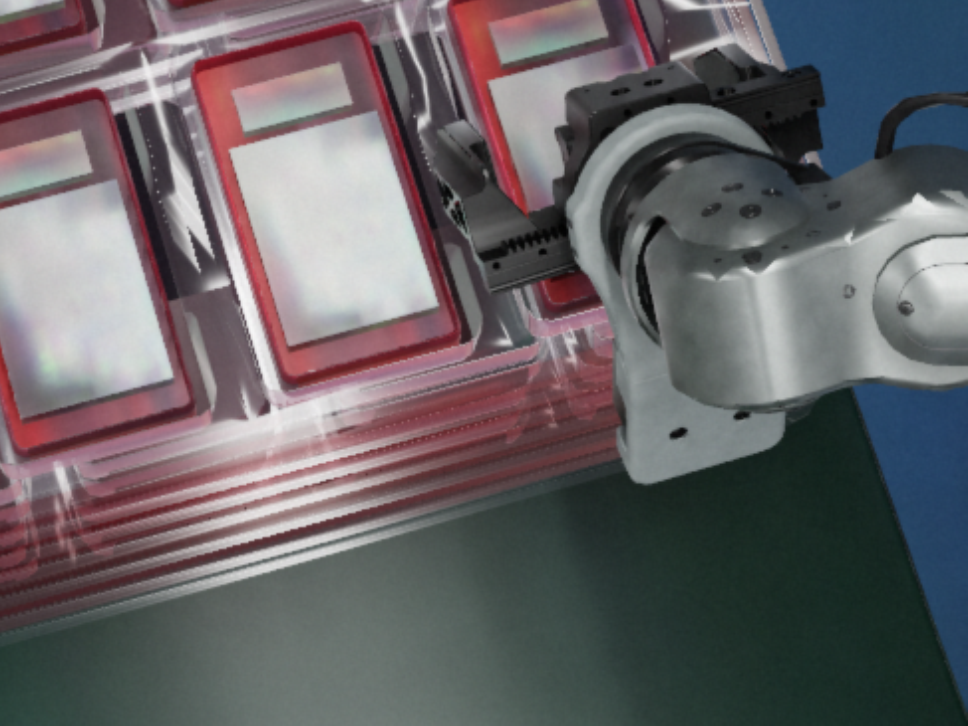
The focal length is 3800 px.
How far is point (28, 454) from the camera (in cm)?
117.0
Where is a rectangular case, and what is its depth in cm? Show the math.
Position in the image: (342, 231)
Edge pixels: (232, 231), (412, 177)
Size in pixels = √((412 - 232)² + (231 - 177)²) = 188 px
Actual size ≈ 6.0 cm
Distance from the camera = focal length · actual size / size in pixels = 3800 · 6.0 / 188 = 121.3 cm
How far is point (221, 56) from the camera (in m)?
1.216
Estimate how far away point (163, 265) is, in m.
1.210
